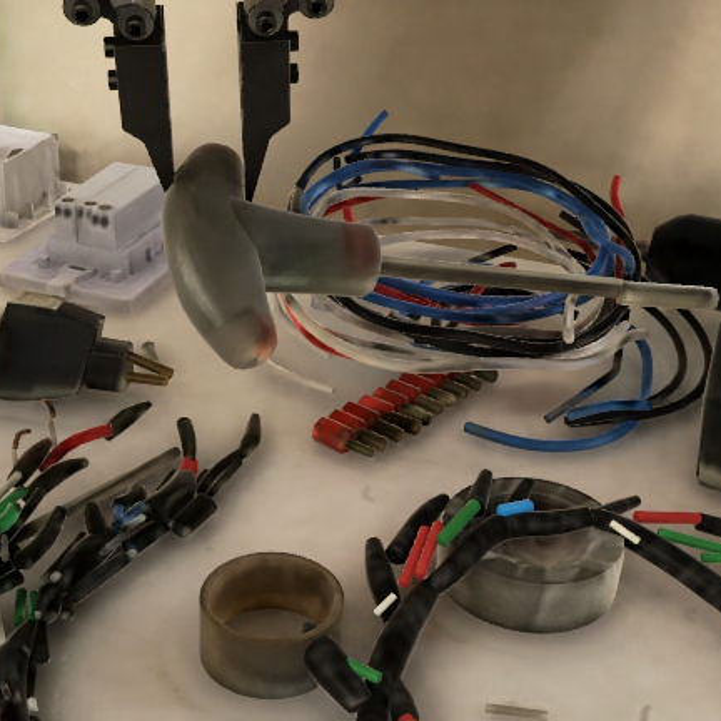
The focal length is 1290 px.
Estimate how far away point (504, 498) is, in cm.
46.0
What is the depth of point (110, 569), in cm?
43.0
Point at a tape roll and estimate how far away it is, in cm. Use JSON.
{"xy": [536, 578], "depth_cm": 41.8}
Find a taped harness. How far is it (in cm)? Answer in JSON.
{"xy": [17, 671], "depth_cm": 37.9}
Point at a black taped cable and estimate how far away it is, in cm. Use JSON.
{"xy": [408, 626], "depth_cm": 39.7}
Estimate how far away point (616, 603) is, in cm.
44.3
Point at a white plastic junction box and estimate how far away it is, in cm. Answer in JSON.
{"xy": [9, 196], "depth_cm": 68.1}
